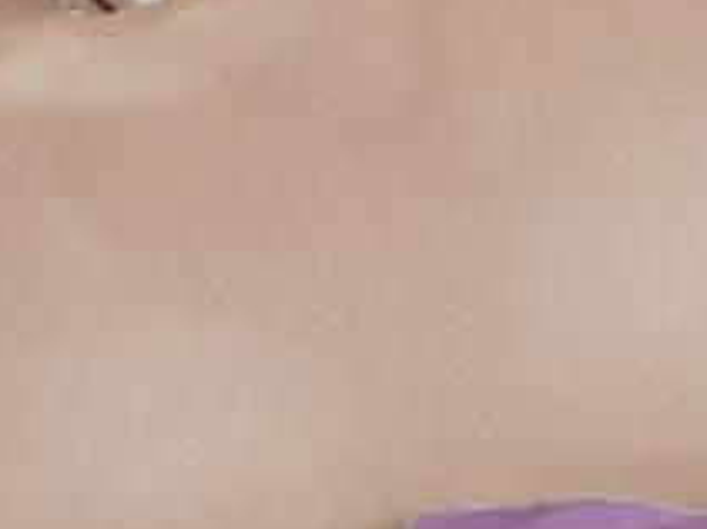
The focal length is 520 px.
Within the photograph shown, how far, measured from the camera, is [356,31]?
0.47 metres

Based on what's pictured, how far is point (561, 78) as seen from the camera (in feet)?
1.36

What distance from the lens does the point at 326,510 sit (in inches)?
16.02

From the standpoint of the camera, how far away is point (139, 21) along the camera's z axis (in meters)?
0.52

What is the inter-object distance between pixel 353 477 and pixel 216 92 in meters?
0.33

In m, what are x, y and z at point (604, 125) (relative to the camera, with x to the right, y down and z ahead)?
(0.203, -0.110, 0.395)

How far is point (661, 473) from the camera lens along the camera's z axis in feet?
1.07

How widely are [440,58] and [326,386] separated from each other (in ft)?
0.91

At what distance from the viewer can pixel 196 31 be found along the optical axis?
19.99 inches

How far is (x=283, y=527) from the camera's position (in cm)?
41.6

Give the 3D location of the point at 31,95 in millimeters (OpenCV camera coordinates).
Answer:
(-225, -119, 549)

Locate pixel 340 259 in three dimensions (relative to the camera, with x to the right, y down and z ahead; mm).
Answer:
(1, 1, 444)

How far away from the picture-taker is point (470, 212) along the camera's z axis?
16.41 inches

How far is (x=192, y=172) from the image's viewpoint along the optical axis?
1.637 ft
